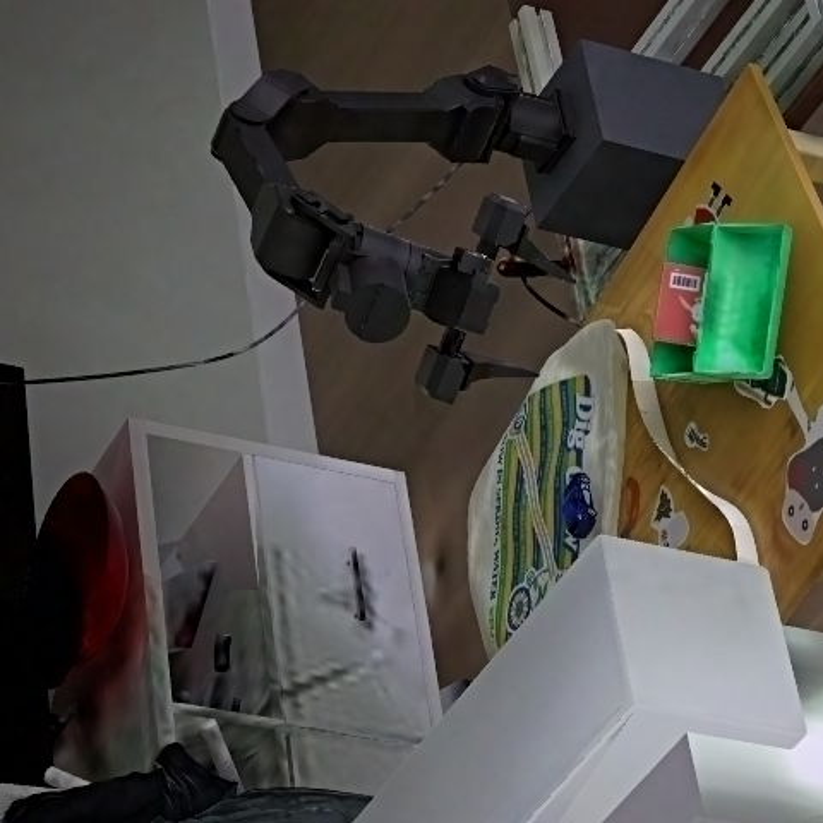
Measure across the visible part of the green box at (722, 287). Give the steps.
Actual size: about 15.0 cm
Edges: (709, 383), (732, 224)
Apparent size = sqrt((732 - 709)^2 + (383 - 224)^2) = 161 px
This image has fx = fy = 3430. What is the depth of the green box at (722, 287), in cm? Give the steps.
Depth = focal length * actual size / apparent size = 3430 * 15.0 / 161 = 319.6 cm
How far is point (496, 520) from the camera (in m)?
3.427
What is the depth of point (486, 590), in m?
3.421
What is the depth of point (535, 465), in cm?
337.8
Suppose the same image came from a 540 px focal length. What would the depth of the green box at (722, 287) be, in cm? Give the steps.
Depth = focal length * actual size / apparent size = 540 * 15.0 / 161 = 50.3 cm
